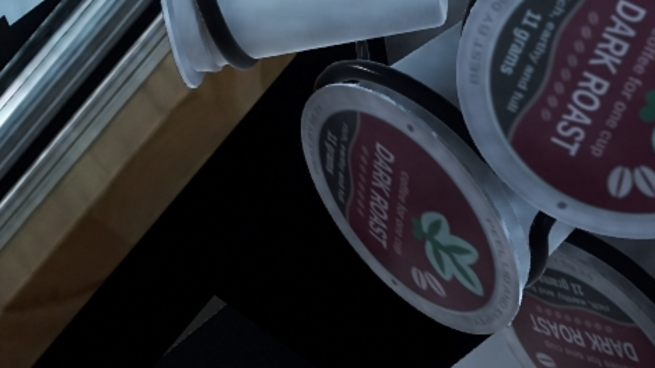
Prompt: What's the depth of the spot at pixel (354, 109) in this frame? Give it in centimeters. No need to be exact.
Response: 44 centimeters

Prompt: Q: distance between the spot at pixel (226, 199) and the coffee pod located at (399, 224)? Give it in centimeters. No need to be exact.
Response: 64 centimeters

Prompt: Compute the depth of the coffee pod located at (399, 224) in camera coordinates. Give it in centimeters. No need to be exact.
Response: 45 centimeters

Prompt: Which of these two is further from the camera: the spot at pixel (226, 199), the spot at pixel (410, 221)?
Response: the spot at pixel (226, 199)

